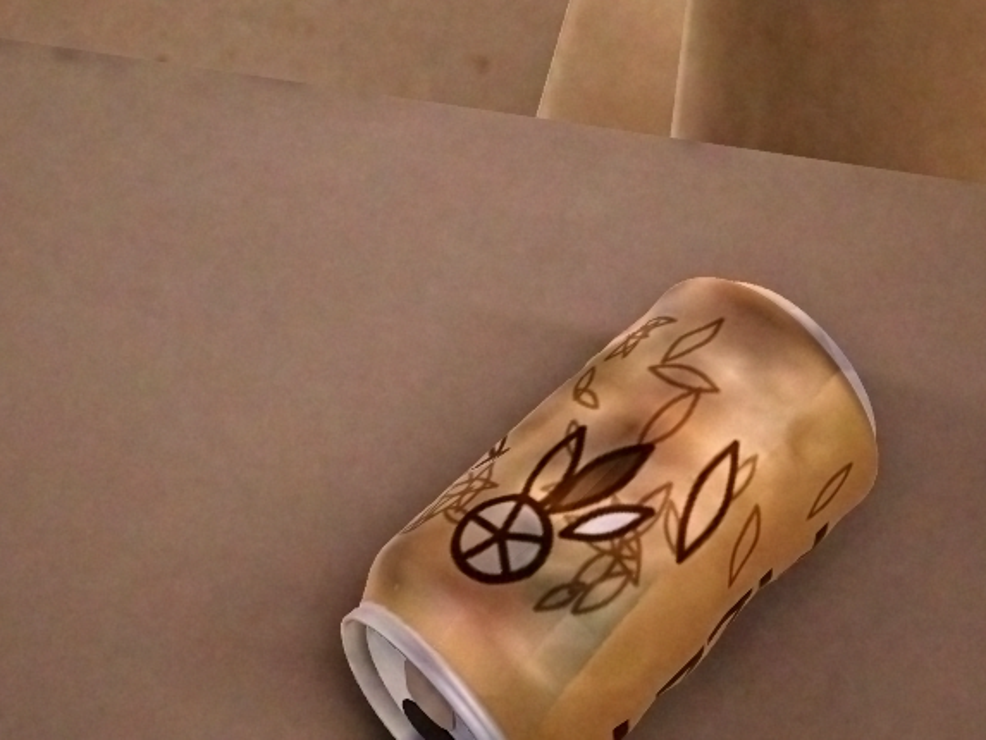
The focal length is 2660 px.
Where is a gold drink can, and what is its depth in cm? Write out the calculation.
Pixel: (477, 598)
Endpoints: (513, 428), (711, 646)
Span in pixels = √((711 - 513)² + (646 - 428)²) = 294 px
Real span ≈ 6.2 cm
Depth = focal length × real span / span in pixels = 2660 × 6.2 / 294 = 56.1 cm
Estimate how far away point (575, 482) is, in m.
0.55
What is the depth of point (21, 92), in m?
0.69
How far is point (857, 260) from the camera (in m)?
0.66
